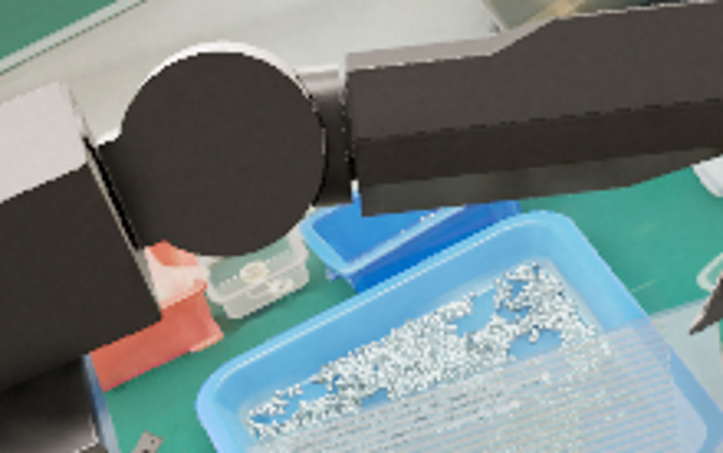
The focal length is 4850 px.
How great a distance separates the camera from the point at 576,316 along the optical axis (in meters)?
3.41

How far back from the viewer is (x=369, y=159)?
2.79 m

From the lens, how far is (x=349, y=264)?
349.5 cm

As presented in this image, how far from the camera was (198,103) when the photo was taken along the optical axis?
2793 millimetres

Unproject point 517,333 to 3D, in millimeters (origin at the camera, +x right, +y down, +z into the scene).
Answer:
(110, 75, 3419)

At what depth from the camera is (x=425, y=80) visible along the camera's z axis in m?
2.80

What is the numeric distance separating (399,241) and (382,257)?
1.8 cm

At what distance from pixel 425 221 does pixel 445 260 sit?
1.42 inches

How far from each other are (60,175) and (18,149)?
0.173 feet

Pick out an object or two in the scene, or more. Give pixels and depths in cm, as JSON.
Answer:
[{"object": "blue tray", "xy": [484, 264], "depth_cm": 348.9}]

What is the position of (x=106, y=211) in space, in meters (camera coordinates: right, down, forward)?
(-0.146, -0.008, 2.779)

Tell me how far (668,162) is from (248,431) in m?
0.70

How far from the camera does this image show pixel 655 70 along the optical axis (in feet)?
9.17

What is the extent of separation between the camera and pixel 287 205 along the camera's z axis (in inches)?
110.17

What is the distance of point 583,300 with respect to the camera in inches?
134.52
